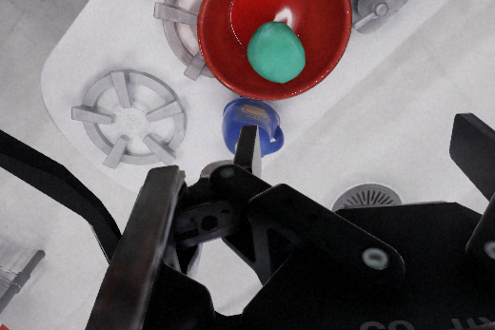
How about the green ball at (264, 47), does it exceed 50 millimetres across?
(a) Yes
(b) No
a
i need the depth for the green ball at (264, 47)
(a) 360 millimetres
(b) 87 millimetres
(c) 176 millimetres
a
